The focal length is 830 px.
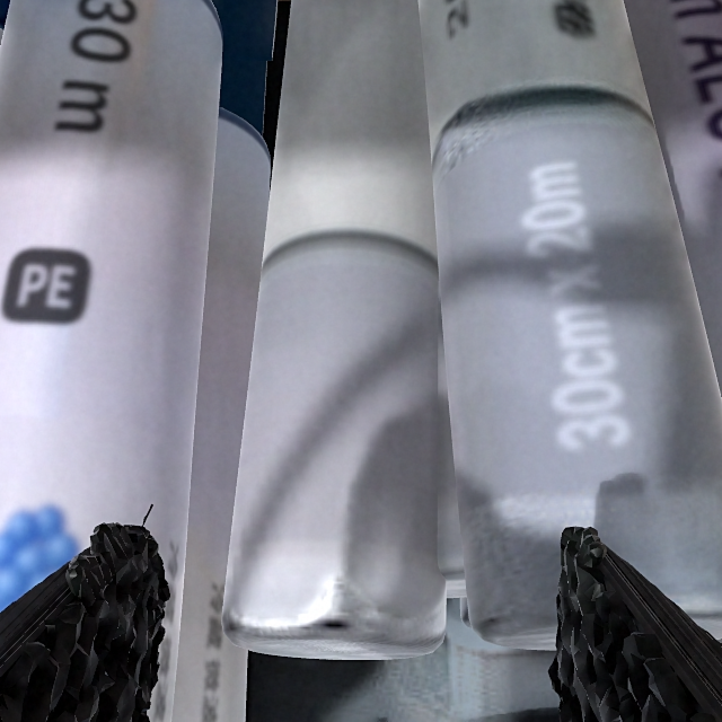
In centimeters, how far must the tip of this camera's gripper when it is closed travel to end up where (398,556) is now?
5.9

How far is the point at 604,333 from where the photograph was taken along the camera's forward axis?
12.3 cm

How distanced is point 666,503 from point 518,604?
0.080ft

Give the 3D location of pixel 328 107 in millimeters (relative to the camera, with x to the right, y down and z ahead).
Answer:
(-8, -60, 197)

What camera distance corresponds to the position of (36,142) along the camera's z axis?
18.3cm

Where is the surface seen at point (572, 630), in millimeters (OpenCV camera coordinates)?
(23, 29, 91)

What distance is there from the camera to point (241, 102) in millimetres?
296

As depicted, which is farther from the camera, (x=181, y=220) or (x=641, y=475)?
(x=181, y=220)

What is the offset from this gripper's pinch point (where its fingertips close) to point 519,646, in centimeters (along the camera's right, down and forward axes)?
(2.6, 2.1, 3.6)

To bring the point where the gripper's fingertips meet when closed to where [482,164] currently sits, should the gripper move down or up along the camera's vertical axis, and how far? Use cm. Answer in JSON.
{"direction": "up", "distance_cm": 5.9}

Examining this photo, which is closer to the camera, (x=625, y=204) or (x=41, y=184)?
(x=625, y=204)

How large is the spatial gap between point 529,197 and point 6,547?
0.108 metres

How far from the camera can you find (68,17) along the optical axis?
0.652ft

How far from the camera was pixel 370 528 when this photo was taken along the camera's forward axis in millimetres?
155

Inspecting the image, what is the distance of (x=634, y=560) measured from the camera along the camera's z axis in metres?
0.109

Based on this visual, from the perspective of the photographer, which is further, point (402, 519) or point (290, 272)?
point (290, 272)

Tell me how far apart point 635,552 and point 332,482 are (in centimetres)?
6.4

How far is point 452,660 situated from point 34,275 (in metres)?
0.157

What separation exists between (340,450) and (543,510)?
0.177 feet

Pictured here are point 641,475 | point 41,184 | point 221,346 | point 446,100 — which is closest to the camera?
point 641,475

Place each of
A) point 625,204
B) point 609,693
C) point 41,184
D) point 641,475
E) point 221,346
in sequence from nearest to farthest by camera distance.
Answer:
point 609,693 → point 641,475 → point 625,204 → point 41,184 → point 221,346

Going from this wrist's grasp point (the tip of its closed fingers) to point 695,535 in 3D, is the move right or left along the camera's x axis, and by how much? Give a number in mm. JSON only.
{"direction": "right", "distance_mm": 46}

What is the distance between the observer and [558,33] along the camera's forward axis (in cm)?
14.9

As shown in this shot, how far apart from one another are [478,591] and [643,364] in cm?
4.1

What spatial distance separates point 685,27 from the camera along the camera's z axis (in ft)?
0.570

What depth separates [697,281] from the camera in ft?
0.503

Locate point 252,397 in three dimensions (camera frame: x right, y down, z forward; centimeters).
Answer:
(-2.3, 0.8, 17.8)
